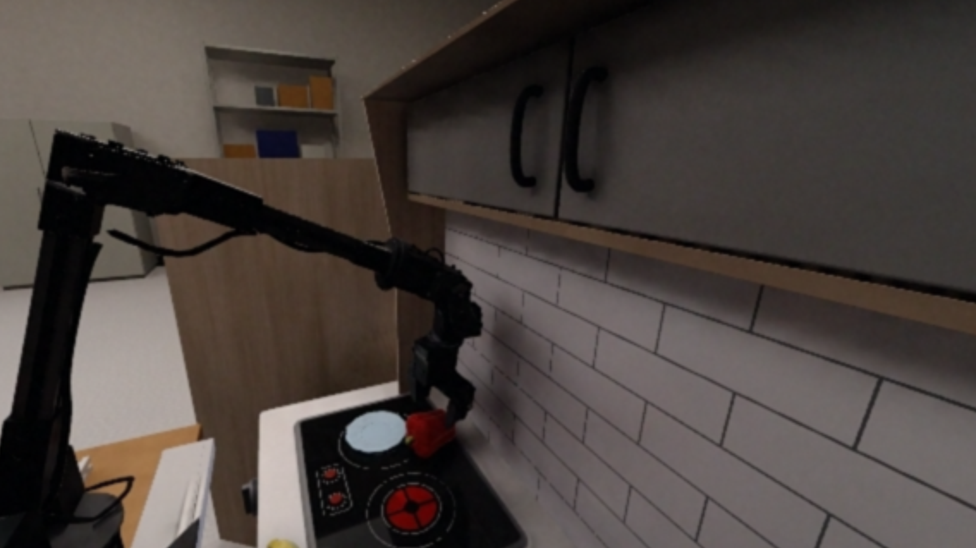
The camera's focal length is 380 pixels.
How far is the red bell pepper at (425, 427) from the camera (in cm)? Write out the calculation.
True size ≈ 4.9 cm
Opposite edges: (415, 414), (439, 447)
Size in pixels = √((439 - 415)² + (447 - 414)²) = 41 px
Distance = focal length × true size / size in pixels = 380 × 4.9 / 41 = 45.4 cm
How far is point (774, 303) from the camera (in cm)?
19.4
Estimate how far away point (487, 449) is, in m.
0.481
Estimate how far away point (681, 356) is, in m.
0.242
